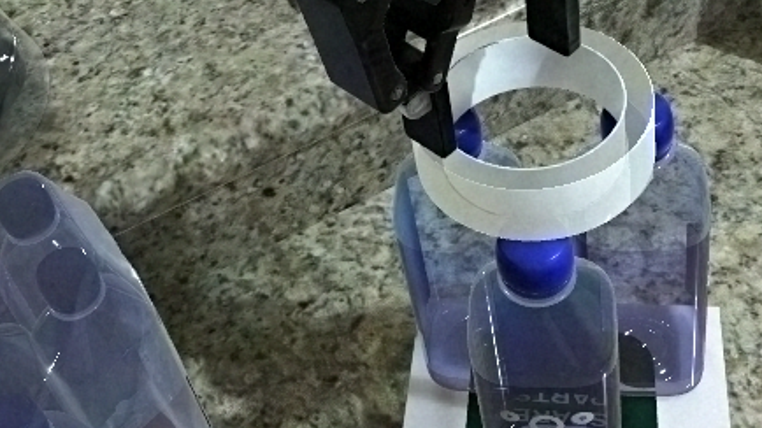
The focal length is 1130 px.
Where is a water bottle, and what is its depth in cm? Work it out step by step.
Location: (552, 427)
Edge pixels: (477, 394), (619, 388)
Apparent size = sqrt((619 - 477)^2 + (394 - 388)^2) = 142 px
Physical size: about 5.9 cm
Depth = focal length * physical size / apparent size = 1130 * 5.9 / 142 = 47.0 cm
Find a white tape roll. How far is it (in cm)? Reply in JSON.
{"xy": [573, 193], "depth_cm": 42.4}
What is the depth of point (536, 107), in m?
0.829
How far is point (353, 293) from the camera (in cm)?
74.9
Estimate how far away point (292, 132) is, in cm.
72.7
